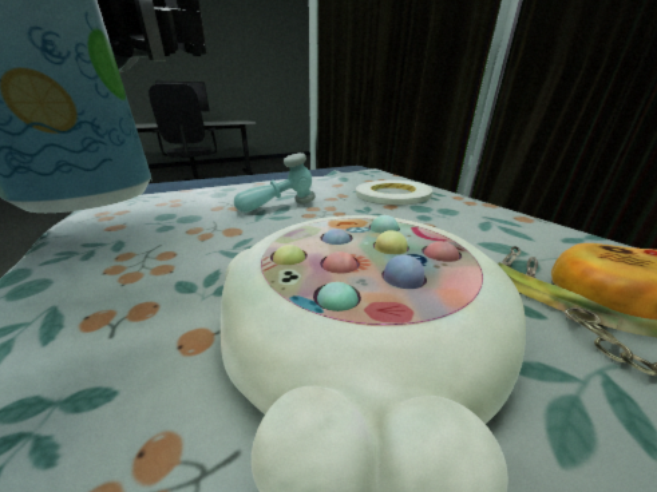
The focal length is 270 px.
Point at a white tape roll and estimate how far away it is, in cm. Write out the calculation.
Pixel: (422, 190)
Edge pixels: (356, 192), (431, 192)
Size in the image = 431 - 356 = 75 px
True size ≈ 12.3 cm
Distance = focal length · true size / size in the image = 270 · 12.3 / 75 = 44.3 cm
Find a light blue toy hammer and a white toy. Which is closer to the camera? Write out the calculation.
Light blue toy hammer: at (296, 174), depth ≈ 40.9 cm
White toy: at (398, 397), depth ≈ 9.9 cm
Depths: 9.9 < 40.9
Answer: white toy
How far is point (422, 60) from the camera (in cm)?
74.1
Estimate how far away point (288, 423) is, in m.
0.078
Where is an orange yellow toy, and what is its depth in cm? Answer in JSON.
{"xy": [616, 296], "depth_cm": 18.3}
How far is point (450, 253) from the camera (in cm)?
17.6
